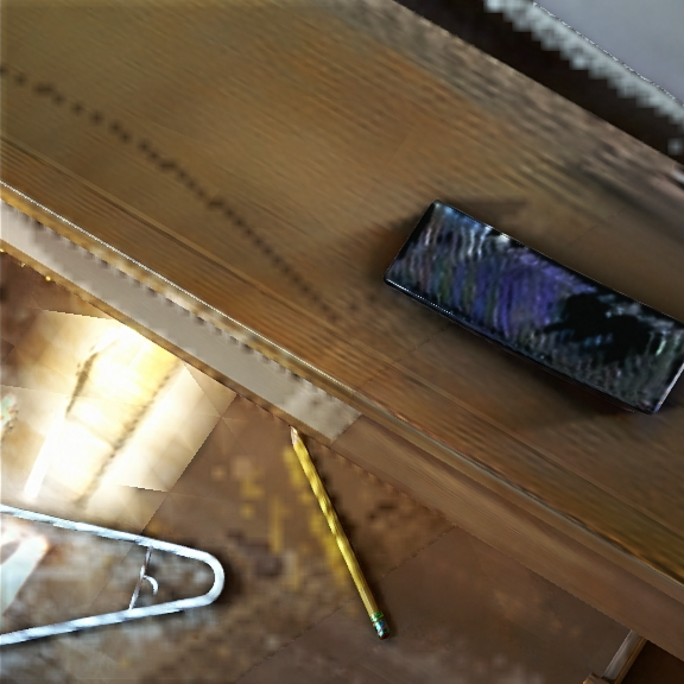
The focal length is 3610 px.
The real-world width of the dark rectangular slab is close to 0.06m.
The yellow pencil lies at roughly 2.58m from the camera.
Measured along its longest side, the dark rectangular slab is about 0.19m.
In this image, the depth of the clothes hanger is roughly 2.56m.
